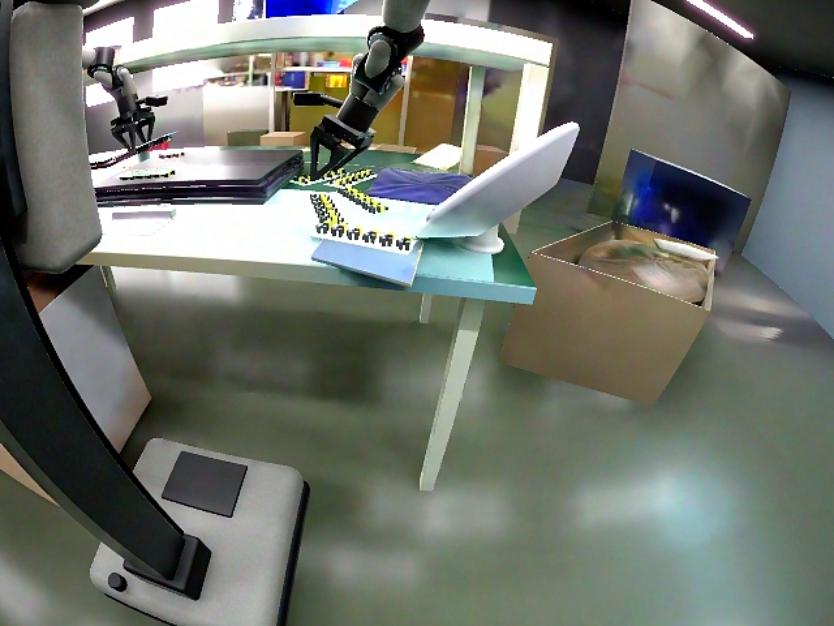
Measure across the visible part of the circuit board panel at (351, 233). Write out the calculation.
True span ~ 17.5 cm
Edges: (315, 226), (414, 246)
Span in the image = sqrt((414 - 315)**2 + (246 - 226)**2) = 101 px
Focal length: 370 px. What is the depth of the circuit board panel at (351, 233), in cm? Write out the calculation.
Depth = focal length * true span / span in the image = 370 * 17.5 / 101 = 64.1 cm
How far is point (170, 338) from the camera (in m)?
1.418
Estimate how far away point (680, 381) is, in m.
1.563
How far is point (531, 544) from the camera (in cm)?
89.9
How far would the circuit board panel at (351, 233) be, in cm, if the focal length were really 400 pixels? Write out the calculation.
Depth = focal length * true span / span in the image = 400 * 17.5 / 101 = 69.3 cm
